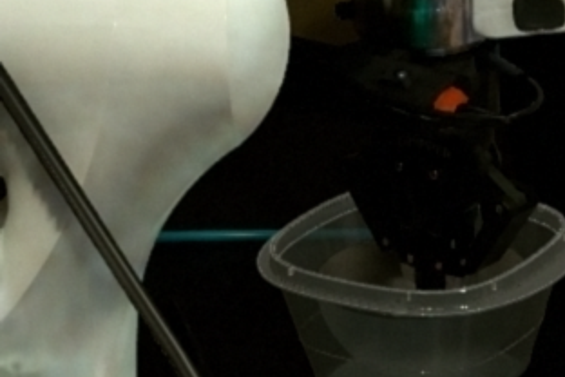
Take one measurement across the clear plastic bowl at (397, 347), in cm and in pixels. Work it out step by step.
Actual span: about 14.9 cm
Edges: (284, 298), (544, 312)
Span in the image = sqrt((544 - 284)^2 + (312 - 298)^2) = 260 px
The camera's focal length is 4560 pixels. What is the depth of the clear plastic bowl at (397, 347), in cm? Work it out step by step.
Depth = focal length * actual span / span in the image = 4560 * 14.9 / 260 = 261.3 cm
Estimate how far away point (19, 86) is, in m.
1.860
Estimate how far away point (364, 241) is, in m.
2.652
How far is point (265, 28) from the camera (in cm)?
188.3
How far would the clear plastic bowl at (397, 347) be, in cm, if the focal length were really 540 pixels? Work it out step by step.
Depth = focal length * actual span / span in the image = 540 * 14.9 / 260 = 30.9 cm
